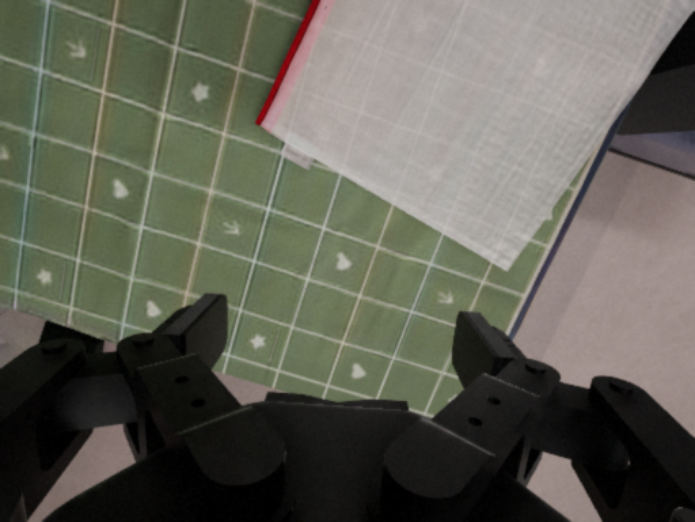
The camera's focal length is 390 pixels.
[request] Need depth of point (367, 216) from the camera. In mm, please.
[reply] 338 mm
[request] quick check: point (240, 180) or point (162, 393) closer to cam?
[reply] Point (162, 393)
[request] For the log: distance between point (367, 216) and point (38, 129) (mm)?
[reply] 280 mm
[request] How far is point (258, 280) from where the picture was taken (mm)?
[reply] 355 mm
[request] What distance separates point (587, 400) from the camera (mm)?
[reply] 98 mm
